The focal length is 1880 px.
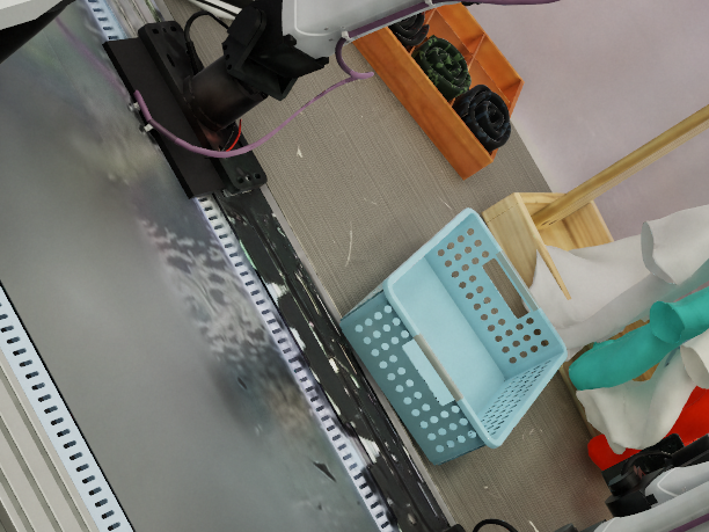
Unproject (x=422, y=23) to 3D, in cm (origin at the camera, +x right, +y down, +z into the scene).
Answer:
(8.7, -30.9, 240.2)

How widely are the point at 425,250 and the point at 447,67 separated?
43.9 cm

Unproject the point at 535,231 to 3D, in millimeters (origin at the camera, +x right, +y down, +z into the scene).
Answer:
(230, -44, 2384)

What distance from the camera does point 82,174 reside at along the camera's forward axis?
1.77 m

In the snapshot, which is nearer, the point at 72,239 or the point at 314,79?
the point at 72,239

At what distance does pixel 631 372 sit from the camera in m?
2.23

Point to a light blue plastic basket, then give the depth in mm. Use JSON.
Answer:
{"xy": [430, 357], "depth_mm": 1941}

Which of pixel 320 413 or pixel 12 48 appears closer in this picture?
pixel 12 48

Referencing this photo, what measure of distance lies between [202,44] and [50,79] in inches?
11.65

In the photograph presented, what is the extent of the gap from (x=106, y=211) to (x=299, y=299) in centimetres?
27.6

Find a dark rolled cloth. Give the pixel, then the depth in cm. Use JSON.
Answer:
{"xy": [489, 131], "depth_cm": 240.3}

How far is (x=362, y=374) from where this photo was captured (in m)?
1.99

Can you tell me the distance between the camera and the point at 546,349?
220.8cm

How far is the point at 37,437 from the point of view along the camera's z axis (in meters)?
1.54

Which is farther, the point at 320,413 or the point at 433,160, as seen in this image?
the point at 433,160

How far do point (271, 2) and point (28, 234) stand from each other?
1.329 ft

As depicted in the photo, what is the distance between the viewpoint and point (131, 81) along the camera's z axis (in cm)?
190.4

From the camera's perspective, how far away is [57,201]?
1.72 metres

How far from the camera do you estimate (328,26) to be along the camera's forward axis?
1.87m
